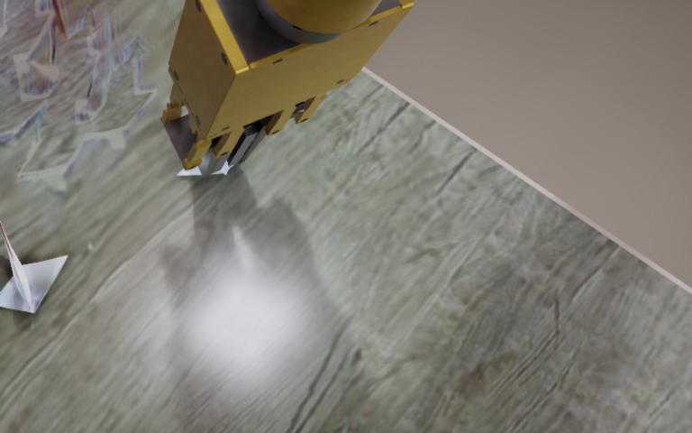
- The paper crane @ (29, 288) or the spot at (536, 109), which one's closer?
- The paper crane @ (29, 288) is the nearer one.
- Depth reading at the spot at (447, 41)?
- It's about 165.8 cm away.
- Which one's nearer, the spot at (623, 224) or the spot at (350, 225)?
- Pretty sure it's the spot at (350, 225).
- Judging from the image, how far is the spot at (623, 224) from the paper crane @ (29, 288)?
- Close to 113.8 cm.
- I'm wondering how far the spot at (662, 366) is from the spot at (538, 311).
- Around 8.0 cm, point to point.
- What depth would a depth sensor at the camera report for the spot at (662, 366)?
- Approximately 57.4 cm.
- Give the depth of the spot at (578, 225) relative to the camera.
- Its depth is about 61.7 cm.
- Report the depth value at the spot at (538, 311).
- I'd say 58.3 cm.
